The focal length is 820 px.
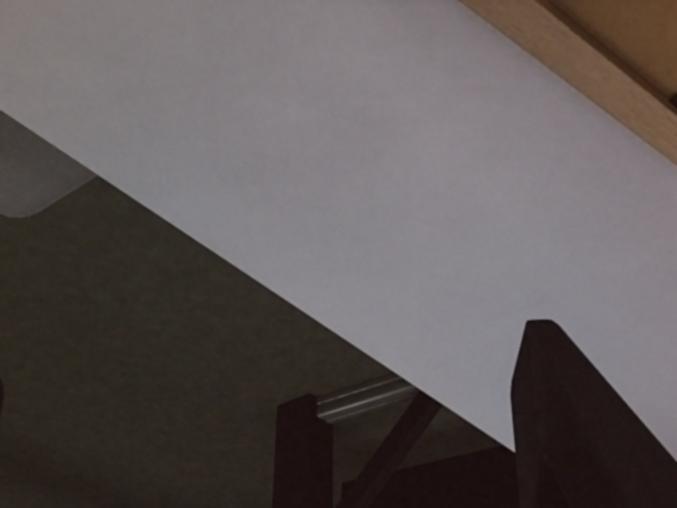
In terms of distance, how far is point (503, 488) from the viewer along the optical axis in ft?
4.93

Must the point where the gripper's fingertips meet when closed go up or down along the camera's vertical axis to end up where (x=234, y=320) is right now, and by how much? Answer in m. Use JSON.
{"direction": "down", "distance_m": 0.101}

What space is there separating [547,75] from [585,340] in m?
0.13

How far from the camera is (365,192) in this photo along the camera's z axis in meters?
0.23

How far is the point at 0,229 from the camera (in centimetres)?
119.1

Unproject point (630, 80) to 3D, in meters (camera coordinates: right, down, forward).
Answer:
(0.058, -0.034, 0.162)

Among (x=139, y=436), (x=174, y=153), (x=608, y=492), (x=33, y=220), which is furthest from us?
(x=139, y=436)

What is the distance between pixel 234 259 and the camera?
0.26 m

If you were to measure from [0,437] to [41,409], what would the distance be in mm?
180

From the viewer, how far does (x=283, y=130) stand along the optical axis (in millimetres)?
213

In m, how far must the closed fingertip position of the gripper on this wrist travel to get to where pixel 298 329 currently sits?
1.32

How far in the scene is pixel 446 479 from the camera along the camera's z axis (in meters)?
1.58

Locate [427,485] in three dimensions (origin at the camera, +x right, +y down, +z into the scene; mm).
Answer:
(173, 452, 1594)

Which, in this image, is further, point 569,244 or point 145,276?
point 145,276

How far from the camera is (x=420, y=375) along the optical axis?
31.8cm

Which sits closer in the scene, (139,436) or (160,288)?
(160,288)

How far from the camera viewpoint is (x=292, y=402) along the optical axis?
5.265 ft

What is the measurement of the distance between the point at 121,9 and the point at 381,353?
0.542 ft

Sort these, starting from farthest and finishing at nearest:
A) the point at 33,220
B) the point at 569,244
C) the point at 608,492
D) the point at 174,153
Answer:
the point at 33,220 > the point at 569,244 > the point at 174,153 > the point at 608,492

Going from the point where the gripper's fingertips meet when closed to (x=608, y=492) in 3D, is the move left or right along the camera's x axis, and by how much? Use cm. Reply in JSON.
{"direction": "right", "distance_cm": 3.2}

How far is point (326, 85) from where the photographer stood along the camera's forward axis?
0.20 metres

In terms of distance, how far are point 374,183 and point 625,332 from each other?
12.2 centimetres

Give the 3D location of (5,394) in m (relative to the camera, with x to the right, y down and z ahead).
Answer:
(-0.652, 0.275, 1.599)

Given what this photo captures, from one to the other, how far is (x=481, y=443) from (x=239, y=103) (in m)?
1.67

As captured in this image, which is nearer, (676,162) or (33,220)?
(676,162)

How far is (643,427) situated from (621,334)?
9.21 inches

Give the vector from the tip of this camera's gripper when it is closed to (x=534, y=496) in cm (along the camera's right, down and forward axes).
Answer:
(3.1, 1.5, -0.9)
